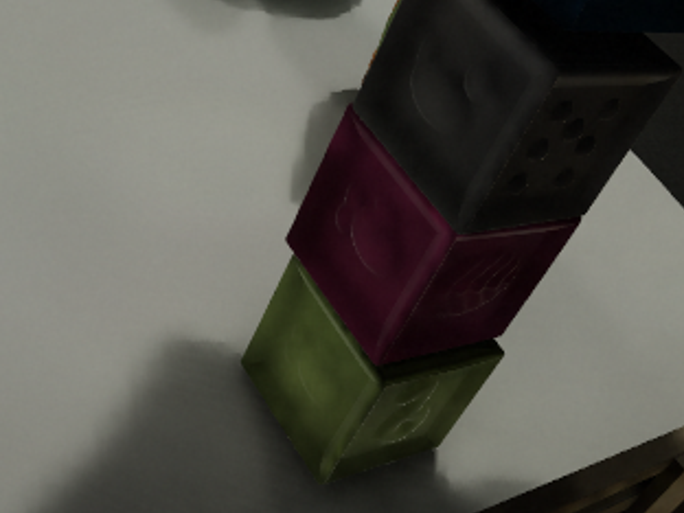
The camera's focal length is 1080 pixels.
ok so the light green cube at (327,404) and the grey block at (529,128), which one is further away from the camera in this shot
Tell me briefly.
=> The light green cube lies farther out.
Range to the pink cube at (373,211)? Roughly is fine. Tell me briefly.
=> The camera is 31 cm from the pink cube at (373,211).
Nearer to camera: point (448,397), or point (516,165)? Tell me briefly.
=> Point (516,165) is in front.
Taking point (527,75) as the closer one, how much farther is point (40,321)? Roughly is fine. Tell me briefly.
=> 9 cm, approximately.
